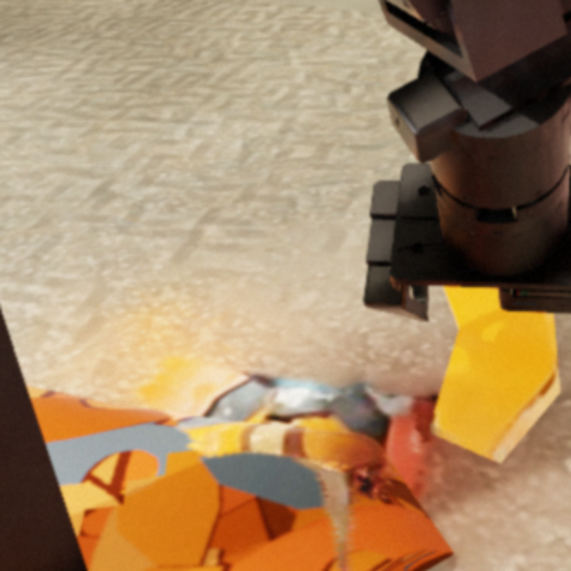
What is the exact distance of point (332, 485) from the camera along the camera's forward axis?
1.404 ft

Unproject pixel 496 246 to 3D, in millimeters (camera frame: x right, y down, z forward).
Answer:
(89, -16, 392)

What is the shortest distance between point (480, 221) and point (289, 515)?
15.1cm

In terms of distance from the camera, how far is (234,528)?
40.9 centimetres

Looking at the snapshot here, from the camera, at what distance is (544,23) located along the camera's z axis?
11.87 inches

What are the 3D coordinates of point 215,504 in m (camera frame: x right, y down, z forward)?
(-0.030, 0.097, 0.425)

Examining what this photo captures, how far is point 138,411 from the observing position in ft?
1.681

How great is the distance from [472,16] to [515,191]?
3.29 inches

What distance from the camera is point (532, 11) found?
29.8 centimetres

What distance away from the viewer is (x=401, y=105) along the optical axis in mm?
333

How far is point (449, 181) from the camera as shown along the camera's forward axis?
0.365m

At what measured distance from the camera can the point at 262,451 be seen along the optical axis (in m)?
0.457

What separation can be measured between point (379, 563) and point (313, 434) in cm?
10.0

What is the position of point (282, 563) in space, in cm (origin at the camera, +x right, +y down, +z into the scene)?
(-0.1, 11.2, 38.7)

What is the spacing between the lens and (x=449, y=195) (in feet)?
1.238
